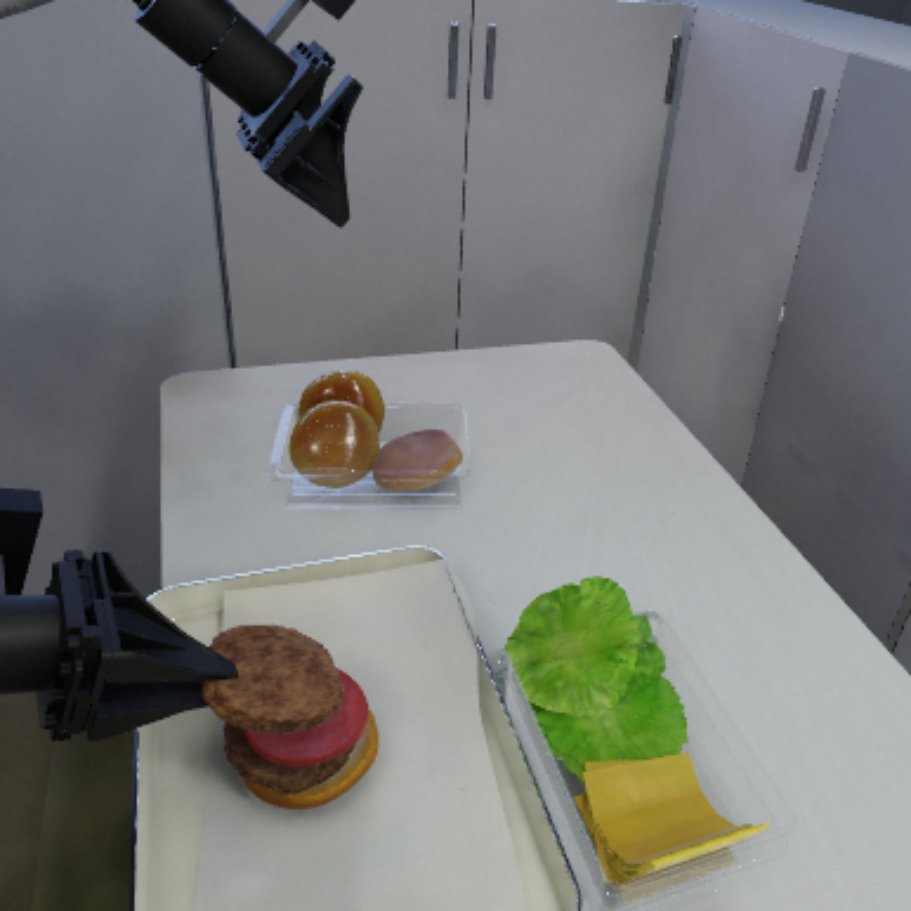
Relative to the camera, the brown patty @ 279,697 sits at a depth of 54.7 centimetres.
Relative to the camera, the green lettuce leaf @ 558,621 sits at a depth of 63.5 centimetres.
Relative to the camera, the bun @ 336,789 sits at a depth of 57.9 centimetres.
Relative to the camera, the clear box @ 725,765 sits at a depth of 60.6 centimetres.
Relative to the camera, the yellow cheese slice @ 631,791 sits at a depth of 58.1 centimetres.
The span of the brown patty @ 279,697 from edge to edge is 7.8 centimetres.
